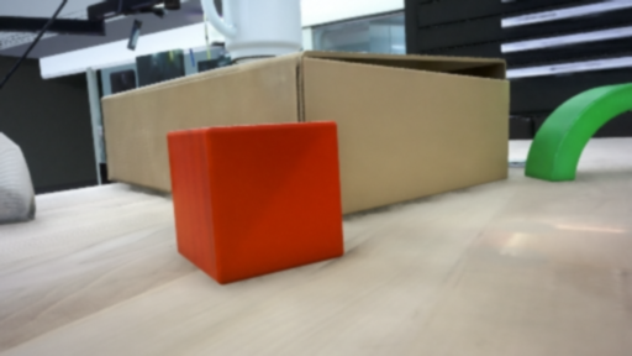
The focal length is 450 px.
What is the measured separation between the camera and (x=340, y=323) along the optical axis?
115 millimetres

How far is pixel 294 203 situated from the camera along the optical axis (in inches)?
6.23

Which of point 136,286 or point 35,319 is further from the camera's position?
point 136,286

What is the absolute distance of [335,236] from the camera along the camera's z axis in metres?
0.169

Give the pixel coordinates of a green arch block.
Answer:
[557,140]

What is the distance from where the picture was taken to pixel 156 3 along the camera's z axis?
779 millimetres

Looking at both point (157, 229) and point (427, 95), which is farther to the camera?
point (427, 95)

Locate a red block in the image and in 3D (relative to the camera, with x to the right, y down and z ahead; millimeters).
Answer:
(221,216), at (-31, 13, 144)

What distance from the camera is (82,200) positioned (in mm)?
367

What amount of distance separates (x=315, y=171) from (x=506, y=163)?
24.8 cm

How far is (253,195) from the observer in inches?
5.90

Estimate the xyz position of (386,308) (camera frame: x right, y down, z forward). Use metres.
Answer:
(0.019, 0.036, 0.123)

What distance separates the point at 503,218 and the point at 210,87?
18.6cm

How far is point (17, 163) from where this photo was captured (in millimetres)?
279

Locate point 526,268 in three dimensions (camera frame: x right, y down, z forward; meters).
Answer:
(0.070, 0.030, 0.148)

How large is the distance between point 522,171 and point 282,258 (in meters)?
0.325

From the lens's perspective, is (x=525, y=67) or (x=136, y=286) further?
(x=525, y=67)

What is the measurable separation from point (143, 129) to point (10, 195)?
118 millimetres

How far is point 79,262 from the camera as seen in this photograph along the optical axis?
0.184 meters
